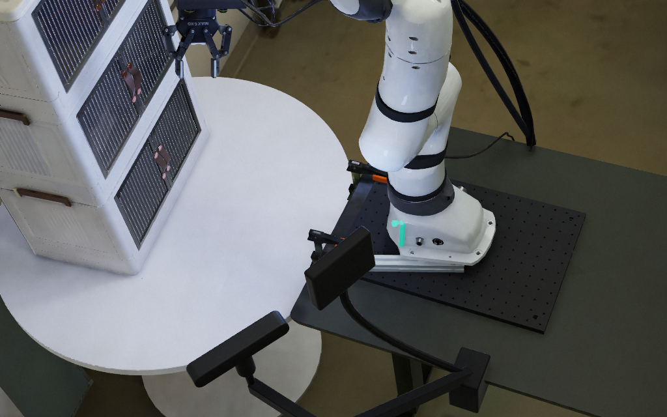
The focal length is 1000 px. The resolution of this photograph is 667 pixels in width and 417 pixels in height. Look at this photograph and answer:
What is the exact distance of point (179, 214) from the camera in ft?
8.144

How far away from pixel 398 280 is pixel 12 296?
96.5 cm

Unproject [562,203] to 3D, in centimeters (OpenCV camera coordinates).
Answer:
(48.9, -1.0, 213.5)

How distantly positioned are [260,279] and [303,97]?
148.5cm

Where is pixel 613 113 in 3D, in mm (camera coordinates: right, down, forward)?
(972, -331, 3472)

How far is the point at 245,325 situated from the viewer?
2.260m

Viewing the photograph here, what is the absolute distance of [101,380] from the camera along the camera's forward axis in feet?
10.029

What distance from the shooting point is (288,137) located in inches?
102.28

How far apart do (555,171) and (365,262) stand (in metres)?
0.729

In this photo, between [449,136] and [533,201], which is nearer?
[533,201]

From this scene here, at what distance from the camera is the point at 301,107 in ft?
8.716

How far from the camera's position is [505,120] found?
351.0 cm

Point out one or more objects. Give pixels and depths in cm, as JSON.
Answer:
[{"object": "white stacked storage cabinet", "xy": [80, 227], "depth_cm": 226.9}, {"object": "cabinet tier", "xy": [58, 162], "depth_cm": 207.9}]

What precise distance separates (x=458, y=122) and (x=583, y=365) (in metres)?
1.744

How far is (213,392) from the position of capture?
2.960m

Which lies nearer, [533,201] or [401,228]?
[401,228]

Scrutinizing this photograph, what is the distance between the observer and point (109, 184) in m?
2.179

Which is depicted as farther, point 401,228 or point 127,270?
point 127,270
